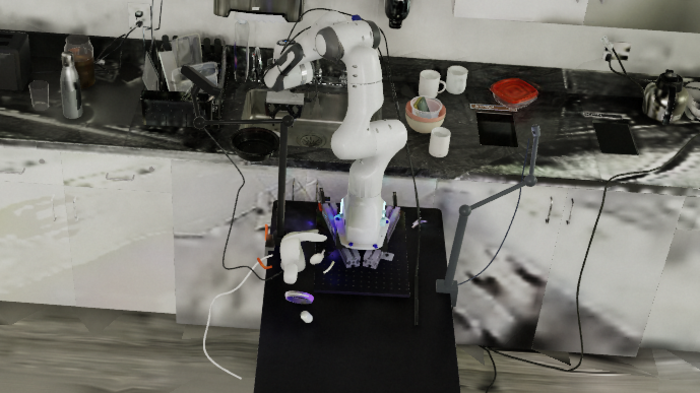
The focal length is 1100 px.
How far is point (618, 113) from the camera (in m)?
4.273
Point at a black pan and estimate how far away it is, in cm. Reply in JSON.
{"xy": [259, 140], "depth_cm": 399.7}
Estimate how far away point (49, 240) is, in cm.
421.4
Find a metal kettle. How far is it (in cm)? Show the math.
Position in the image: (666, 110)
Edges: (648, 117), (682, 83)
Apparent span = √((682 − 648)² + (117 − 83)²) = 48 px
Actual span ≈ 18.0 cm
Depth = focal length × actual span / apparent span = 1100 × 18.0 / 48 = 412.5 cm
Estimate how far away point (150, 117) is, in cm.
393.8
